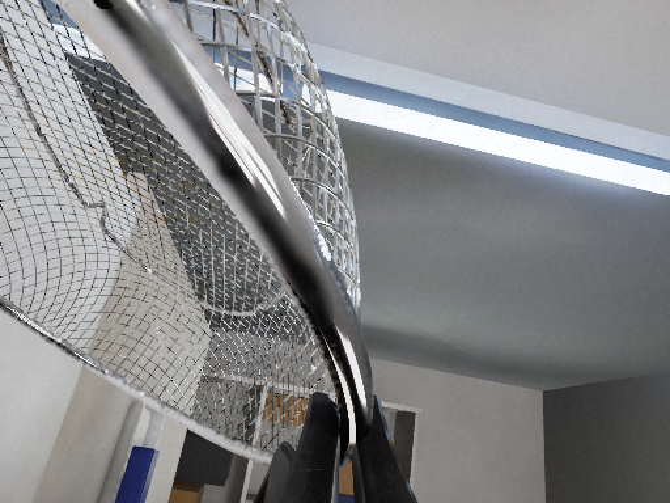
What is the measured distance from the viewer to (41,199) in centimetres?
41.6

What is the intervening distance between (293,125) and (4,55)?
0.117 metres

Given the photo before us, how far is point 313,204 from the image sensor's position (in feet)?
0.209

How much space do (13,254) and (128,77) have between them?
0.438m

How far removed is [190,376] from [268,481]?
1417mm

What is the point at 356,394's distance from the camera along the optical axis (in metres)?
0.075

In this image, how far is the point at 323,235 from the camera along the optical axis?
6.8 centimetres

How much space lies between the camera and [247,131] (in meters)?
0.042

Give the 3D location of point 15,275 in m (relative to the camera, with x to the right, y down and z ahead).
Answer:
(-0.278, 0.021, 0.400)

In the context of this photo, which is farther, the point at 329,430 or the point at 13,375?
the point at 13,375

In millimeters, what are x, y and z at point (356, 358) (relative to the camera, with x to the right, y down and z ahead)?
(3, 15, 67)

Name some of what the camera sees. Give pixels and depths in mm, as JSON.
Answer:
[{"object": "silver wire mesh basket", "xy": [173, 85], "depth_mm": 37}]

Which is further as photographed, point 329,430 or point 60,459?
point 60,459

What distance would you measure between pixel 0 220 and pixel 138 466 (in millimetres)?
735

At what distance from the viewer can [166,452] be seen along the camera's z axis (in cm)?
135.7

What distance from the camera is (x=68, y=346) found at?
275 mm

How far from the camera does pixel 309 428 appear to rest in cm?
10.3

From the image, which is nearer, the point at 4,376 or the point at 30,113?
the point at 30,113
